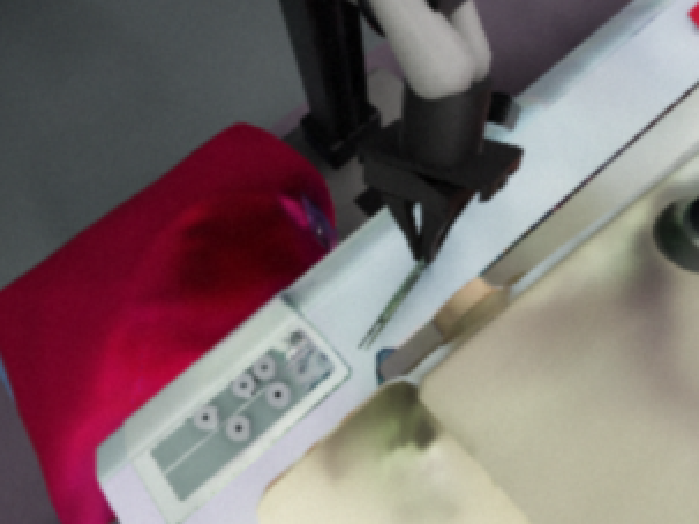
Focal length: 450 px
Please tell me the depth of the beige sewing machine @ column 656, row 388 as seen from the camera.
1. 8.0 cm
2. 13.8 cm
2.
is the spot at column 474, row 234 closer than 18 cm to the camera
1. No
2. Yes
1.
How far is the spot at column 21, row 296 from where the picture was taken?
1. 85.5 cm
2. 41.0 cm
1.
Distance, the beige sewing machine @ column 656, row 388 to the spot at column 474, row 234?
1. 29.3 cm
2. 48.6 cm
1.
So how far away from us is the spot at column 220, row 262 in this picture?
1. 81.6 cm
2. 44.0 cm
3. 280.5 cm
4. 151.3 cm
1.
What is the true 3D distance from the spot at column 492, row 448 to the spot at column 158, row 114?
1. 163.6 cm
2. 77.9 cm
1.
